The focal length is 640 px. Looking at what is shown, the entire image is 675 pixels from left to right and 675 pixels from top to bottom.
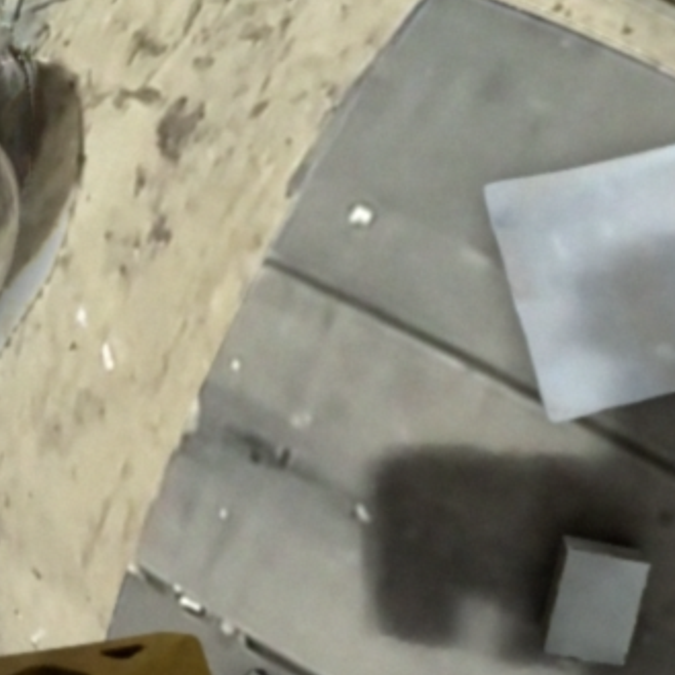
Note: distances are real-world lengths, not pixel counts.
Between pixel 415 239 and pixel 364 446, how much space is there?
0.071 meters

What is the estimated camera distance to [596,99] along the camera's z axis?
20.2cm

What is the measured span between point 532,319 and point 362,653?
128mm

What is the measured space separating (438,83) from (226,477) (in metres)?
0.158

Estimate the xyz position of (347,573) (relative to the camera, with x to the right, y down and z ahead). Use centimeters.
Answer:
(0.2, 8.0, 20.8)

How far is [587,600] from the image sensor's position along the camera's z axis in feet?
0.557

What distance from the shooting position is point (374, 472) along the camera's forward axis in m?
0.209

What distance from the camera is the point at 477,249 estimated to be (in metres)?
0.207

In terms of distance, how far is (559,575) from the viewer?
17.6 cm

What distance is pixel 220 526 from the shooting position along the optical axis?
222 millimetres

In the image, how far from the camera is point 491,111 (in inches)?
8.31

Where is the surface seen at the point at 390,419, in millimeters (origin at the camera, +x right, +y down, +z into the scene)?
(17, 27, 209)

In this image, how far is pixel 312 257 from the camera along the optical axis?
222 mm

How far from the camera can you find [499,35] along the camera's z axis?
214 millimetres

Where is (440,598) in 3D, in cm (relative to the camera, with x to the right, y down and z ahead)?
(3.3, 8.6, 19.9)

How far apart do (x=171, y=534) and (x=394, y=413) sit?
0.316 feet

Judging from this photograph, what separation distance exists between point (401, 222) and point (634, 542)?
0.132 metres
